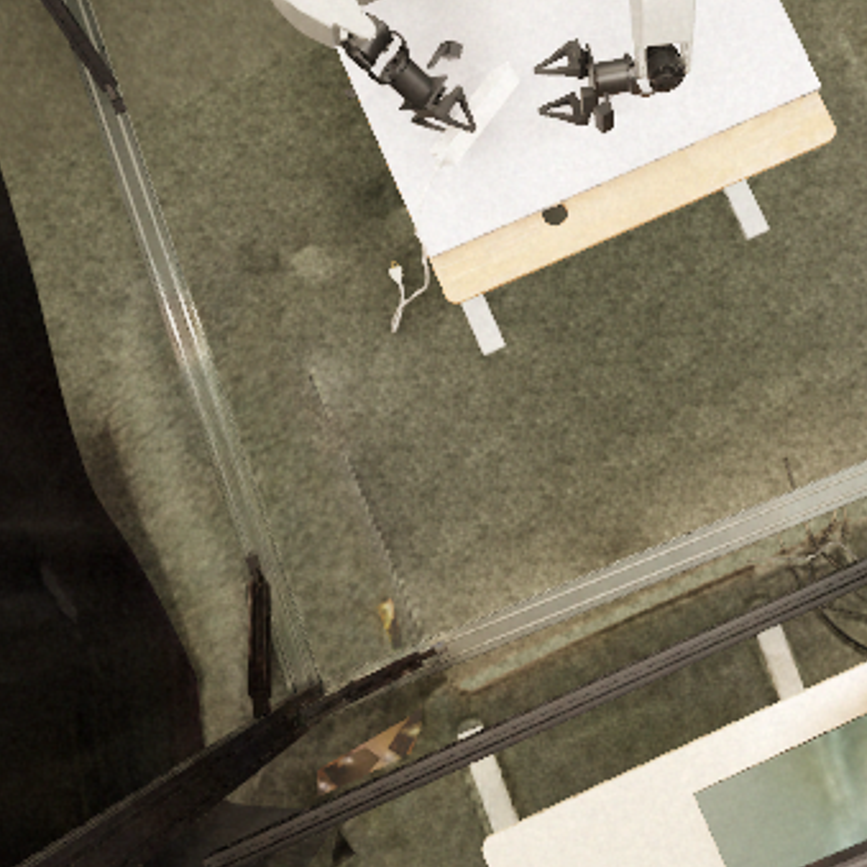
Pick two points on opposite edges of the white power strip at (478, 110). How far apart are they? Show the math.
Physical size ~ 21.2 cm
Edge pixels: (436, 165), (511, 69)
Size in the image = sqrt((511 - 436)**2 + (165 - 69)**2) = 122 px
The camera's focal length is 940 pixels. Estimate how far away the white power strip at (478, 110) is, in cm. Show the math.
Depth = focal length * physical size / size in the image = 940 * 21.2 / 122 = 163.3 cm
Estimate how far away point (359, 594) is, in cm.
230.1
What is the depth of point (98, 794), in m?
1.804
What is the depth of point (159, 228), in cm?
237.9
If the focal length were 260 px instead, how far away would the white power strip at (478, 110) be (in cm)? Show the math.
Depth = focal length * physical size / size in the image = 260 * 21.2 / 122 = 45.2 cm
